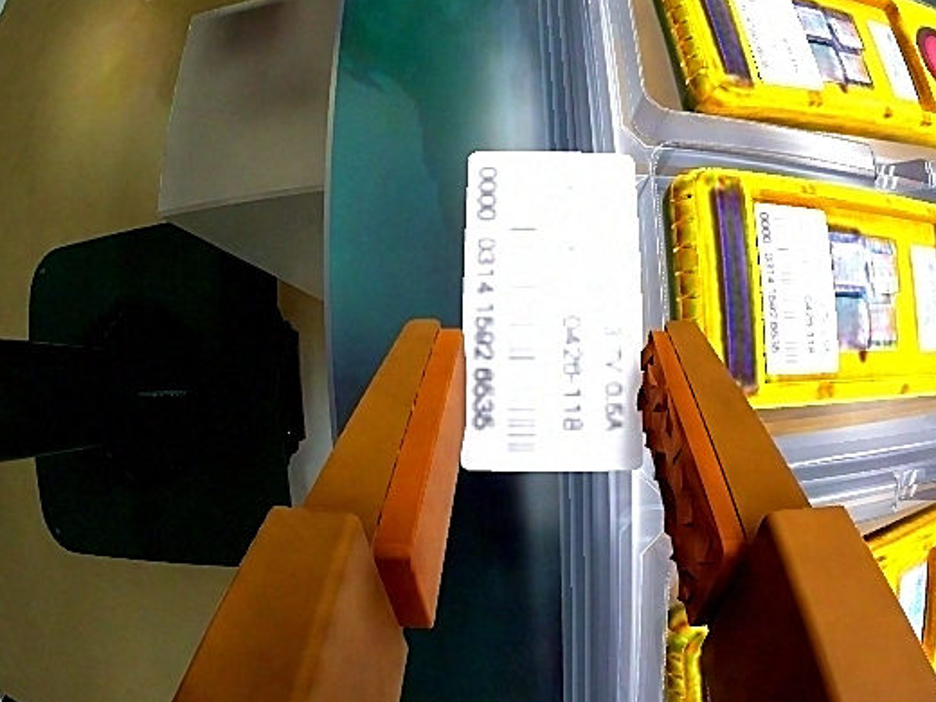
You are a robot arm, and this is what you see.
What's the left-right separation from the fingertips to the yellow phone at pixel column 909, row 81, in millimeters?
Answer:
132 mm right
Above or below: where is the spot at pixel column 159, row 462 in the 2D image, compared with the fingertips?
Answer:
Below
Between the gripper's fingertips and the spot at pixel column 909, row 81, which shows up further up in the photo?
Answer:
The spot at pixel column 909, row 81
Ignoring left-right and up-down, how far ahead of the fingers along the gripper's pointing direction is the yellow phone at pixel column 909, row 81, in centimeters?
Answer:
Approximately 11.3 cm
